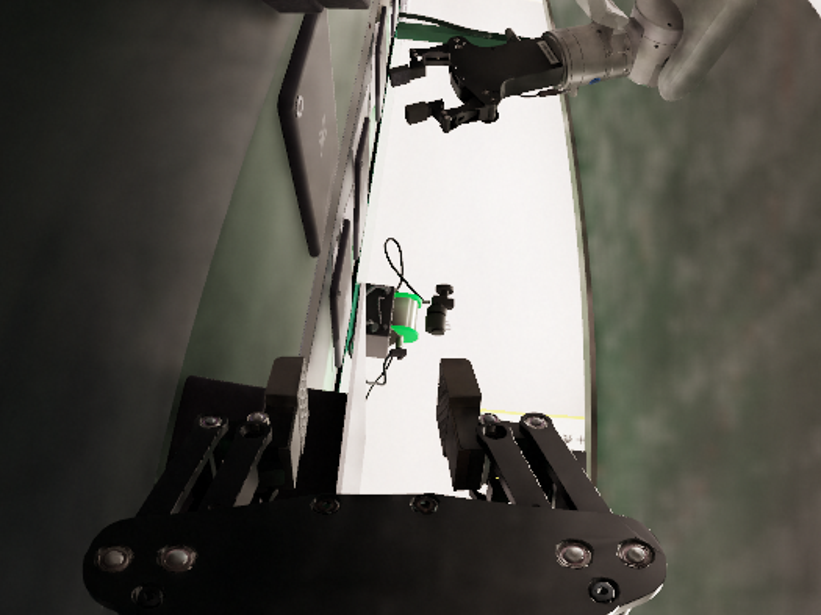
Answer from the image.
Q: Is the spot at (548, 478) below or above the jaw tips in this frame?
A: below
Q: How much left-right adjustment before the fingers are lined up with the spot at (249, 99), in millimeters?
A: left: 52
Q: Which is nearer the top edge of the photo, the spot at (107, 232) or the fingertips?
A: the spot at (107, 232)
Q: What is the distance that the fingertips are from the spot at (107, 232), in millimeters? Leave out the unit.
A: 80
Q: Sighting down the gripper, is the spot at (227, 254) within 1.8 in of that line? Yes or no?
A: no
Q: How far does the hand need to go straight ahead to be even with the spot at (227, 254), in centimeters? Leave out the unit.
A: 12.6
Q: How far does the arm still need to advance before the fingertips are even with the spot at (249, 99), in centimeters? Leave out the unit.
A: 12.2
